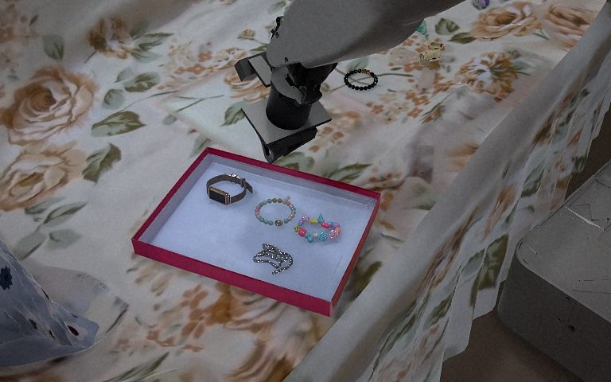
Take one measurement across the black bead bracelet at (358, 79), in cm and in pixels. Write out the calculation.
True span ≈ 6.0 cm
Endpoints: (344, 79), (377, 79)
Apparent span = 377 − 344 = 33 px
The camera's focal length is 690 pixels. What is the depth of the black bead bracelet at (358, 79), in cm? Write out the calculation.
Depth = focal length × true span / apparent span = 690 × 6.0 / 33 = 125.5 cm
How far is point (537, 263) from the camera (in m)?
1.276
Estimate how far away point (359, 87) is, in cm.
123.9
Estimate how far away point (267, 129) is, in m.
0.882
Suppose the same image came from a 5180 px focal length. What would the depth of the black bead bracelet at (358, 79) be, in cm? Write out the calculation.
Depth = focal length × true span / apparent span = 5180 × 6.0 / 33 = 941.8 cm
